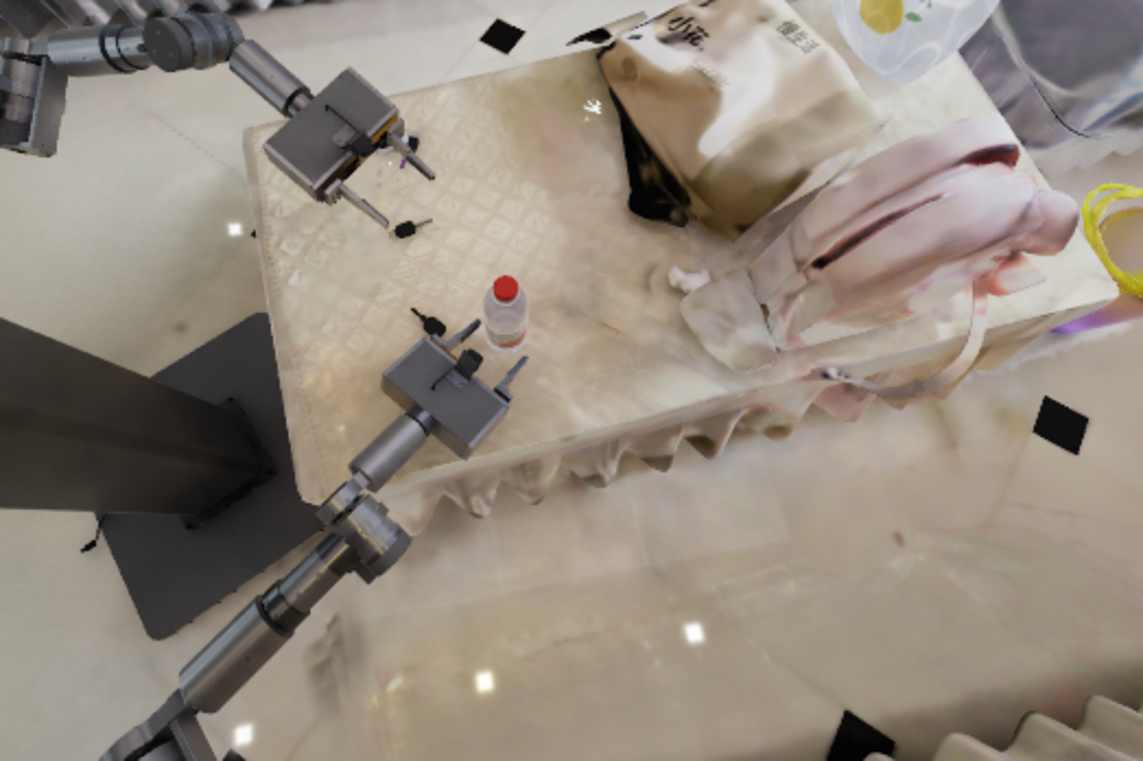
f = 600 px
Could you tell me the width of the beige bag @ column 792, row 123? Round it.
0.34 m or so.

